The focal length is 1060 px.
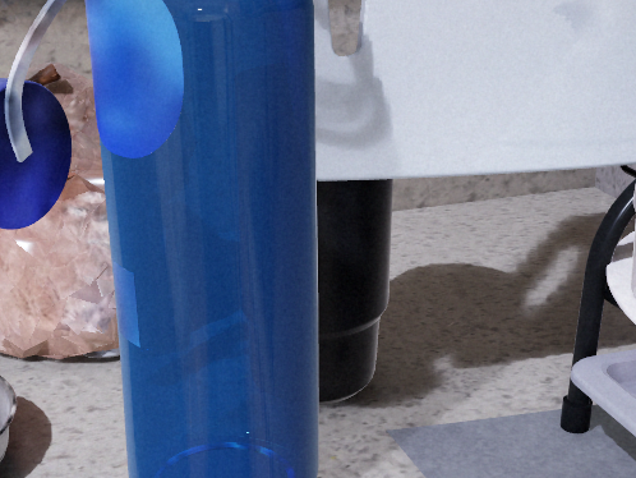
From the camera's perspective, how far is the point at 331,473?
52.9 cm

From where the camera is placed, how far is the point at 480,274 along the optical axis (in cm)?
77.3

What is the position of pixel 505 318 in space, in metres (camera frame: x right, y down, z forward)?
(0.124, 0.053, 0.700)

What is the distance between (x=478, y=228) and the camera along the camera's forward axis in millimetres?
864

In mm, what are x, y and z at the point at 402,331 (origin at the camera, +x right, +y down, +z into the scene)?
(55, 60, 682)

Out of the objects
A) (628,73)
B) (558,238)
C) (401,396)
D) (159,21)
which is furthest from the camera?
(558,238)

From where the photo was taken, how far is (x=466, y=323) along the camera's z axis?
0.693 metres

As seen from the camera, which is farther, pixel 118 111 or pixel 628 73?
pixel 628 73

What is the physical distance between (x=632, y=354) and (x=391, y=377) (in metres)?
0.148

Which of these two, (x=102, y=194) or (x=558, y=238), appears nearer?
(x=102, y=194)

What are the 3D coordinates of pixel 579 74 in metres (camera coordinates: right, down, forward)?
(0.128, -0.080, 0.518)

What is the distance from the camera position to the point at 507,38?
50.5 cm

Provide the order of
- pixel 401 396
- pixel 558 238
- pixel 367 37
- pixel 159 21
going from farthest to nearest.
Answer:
pixel 558 238, pixel 401 396, pixel 367 37, pixel 159 21

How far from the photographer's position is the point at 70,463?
538mm

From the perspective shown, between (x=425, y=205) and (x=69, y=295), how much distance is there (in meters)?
0.385

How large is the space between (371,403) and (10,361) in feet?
0.725

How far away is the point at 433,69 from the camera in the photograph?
49.5 cm

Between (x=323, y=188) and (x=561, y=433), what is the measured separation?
0.597 feet

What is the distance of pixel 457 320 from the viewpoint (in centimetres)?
69.8

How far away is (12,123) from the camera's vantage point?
0.471 metres

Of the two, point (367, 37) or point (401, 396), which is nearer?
point (367, 37)

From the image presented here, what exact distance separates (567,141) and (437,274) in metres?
0.267

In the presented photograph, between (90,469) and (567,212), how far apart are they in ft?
1.677
